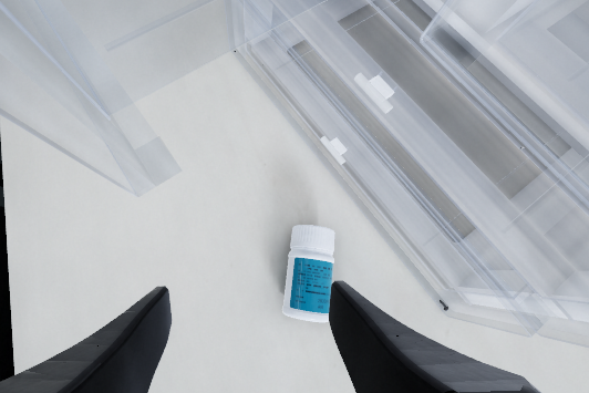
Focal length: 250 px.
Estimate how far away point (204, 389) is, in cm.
20.2
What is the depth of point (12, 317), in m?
0.212
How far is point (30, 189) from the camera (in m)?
0.241
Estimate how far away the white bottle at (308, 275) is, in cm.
18.3
